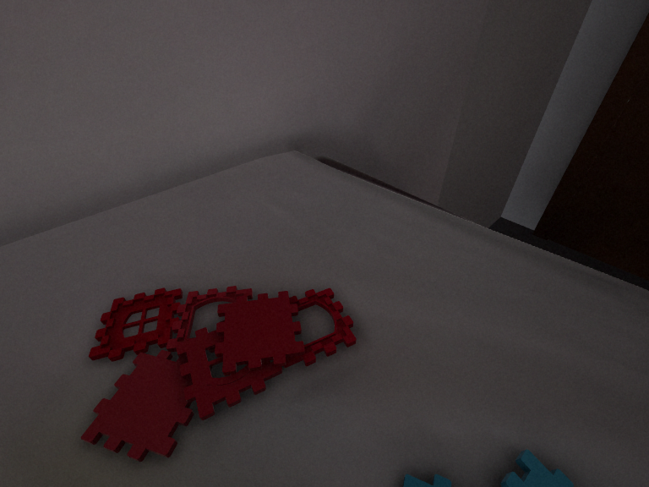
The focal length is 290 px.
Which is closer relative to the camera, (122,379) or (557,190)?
(122,379)

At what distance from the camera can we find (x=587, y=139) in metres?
1.164

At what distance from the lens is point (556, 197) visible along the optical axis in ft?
4.358

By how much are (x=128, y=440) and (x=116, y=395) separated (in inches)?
1.13

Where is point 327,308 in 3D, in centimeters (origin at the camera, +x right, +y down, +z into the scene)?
(0.2, 4.6, 21.0)

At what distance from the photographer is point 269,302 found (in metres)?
0.204

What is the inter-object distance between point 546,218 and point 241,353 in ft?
5.433

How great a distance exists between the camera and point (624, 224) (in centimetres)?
120.1

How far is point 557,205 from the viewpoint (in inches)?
52.70

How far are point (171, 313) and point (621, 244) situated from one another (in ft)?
5.584

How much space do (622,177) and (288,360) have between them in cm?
156.0

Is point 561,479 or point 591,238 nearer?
point 561,479

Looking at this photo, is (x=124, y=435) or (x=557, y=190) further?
(x=557, y=190)

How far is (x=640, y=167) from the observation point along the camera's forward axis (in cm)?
109.7

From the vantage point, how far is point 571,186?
1.268 meters

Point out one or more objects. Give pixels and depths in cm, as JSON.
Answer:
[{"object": "red notched tile", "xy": [323, 343], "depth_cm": 19.1}, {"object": "red frame tile", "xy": [194, 298], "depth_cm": 22.2}, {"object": "solid red tile", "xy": [147, 401], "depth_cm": 16.3}]

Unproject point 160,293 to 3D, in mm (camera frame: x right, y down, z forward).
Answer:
(-125, 38, 225)

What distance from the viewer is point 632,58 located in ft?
3.246
